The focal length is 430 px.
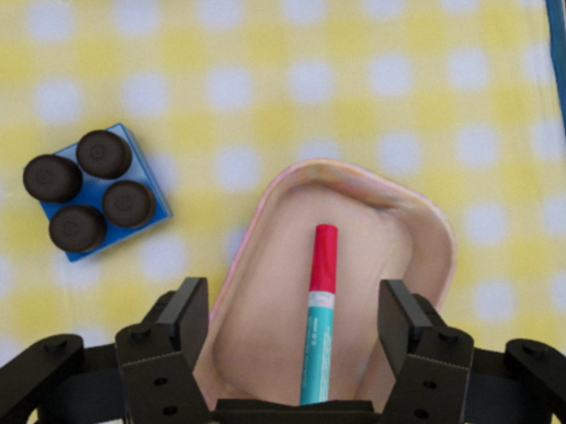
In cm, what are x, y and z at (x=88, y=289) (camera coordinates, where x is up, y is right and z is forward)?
(-5.0, -12.6, 28.2)

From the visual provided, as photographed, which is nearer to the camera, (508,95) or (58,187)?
(58,187)

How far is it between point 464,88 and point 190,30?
0.191 meters

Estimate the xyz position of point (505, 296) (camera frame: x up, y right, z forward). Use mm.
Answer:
(-59, 154, 297)

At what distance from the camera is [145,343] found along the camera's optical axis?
4.12 inches

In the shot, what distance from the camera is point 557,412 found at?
8.6 centimetres

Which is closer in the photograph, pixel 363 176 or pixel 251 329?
pixel 363 176

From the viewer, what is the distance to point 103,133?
9.73 inches

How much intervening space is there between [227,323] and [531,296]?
21.0cm

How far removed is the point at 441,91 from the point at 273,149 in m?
0.123

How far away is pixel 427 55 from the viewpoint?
296 mm

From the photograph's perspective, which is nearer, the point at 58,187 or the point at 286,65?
the point at 58,187

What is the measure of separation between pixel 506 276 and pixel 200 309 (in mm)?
240

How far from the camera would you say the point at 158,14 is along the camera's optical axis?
0.286 metres

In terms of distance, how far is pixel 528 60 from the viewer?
30.0 centimetres

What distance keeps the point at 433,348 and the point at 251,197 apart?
199 millimetres

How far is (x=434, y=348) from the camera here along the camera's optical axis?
0.102 metres

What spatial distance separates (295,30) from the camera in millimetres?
291

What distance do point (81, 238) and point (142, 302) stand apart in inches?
2.47

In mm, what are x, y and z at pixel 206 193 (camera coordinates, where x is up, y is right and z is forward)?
(12, -50, 287)

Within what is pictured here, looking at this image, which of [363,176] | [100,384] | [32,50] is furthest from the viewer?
[32,50]

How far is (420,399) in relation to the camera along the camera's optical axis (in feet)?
0.251

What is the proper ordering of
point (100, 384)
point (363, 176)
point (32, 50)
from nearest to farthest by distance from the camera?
point (100, 384), point (363, 176), point (32, 50)
